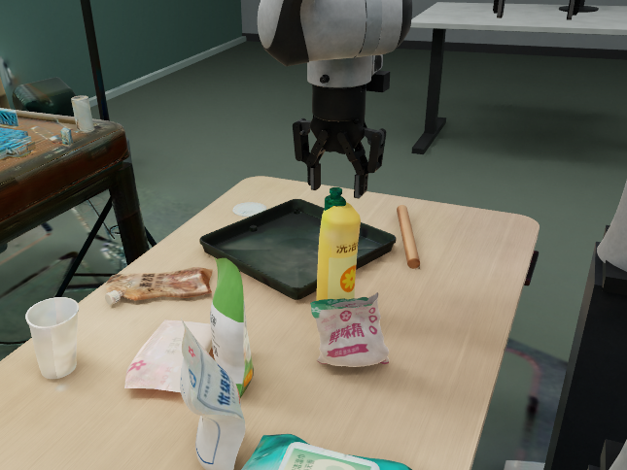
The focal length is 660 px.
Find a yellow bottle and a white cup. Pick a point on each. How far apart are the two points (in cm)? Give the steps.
Yellow bottle: pixel (333, 286), depth ≈ 104.3 cm
White cup: pixel (49, 345), depth ≈ 95.6 cm
Gap in the image plane ≈ 42.9 cm
Depth gap = 104.3 − 95.6 = 8.7 cm
Distance = √(gap in the image plane² + depth gap²) = √(42.9² + 8.7²) = 43.8 cm
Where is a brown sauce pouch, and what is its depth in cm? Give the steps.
Position in the image: (160, 284)
Edge pixels: (107, 290), (208, 280)
Size in pixels = √((208 − 107)² + (290 − 280)²) = 101 px
Real size ≈ 18.4 cm
Distance from the camera = focal length × real size / size in pixels = 660 × 18.4 / 101 = 120.2 cm
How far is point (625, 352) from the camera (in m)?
0.942
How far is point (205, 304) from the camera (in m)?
1.159
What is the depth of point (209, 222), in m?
1.454
